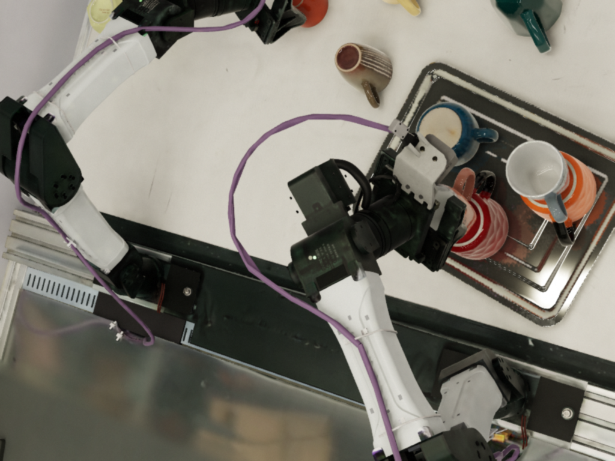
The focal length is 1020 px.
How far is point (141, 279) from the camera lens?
156.4 centimetres

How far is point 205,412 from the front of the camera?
1.580 meters

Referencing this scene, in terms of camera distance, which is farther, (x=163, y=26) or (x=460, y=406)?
(x=163, y=26)

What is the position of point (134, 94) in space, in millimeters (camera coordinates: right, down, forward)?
(-290, -228, 1709)

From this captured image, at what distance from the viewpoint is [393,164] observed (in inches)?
46.54

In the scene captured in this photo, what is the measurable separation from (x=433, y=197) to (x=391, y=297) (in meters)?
0.383

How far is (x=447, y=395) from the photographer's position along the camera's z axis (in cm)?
119.2

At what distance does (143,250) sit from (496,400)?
68.9 centimetres

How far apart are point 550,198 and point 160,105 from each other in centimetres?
72.5

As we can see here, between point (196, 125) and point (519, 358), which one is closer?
point (519, 358)

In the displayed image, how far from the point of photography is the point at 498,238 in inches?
54.08

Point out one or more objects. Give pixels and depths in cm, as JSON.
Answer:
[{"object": "brown mug", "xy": [376, 69], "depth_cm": 146.2}, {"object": "blue grey mug", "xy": [536, 179], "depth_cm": 129.6}]

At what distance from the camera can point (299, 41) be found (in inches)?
62.27

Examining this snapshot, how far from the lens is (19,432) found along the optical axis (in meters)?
1.735

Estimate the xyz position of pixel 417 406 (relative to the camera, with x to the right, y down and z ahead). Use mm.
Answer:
(105, 169, 981)

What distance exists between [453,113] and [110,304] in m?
0.665

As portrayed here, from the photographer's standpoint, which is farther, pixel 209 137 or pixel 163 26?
pixel 209 137

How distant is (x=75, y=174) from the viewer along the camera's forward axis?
1316mm
